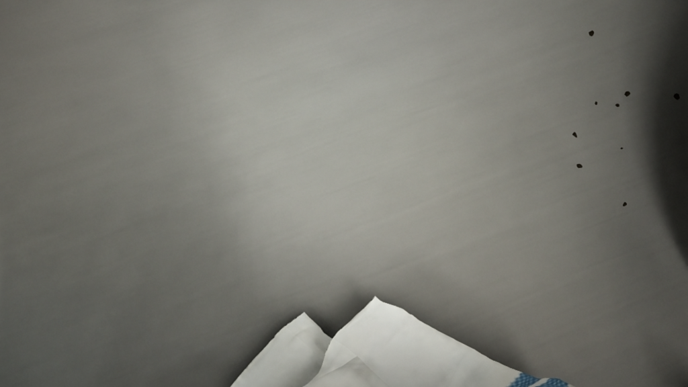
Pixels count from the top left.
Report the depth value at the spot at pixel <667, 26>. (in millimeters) 412 millimeters
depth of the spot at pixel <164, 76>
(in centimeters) 38.8 centimeters
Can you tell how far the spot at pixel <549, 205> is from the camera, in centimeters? 37.3 centimeters
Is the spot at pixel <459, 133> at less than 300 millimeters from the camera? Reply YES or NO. NO
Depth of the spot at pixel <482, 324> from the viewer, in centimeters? 35.1 centimeters
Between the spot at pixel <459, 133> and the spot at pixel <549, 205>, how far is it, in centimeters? 5.4 centimeters
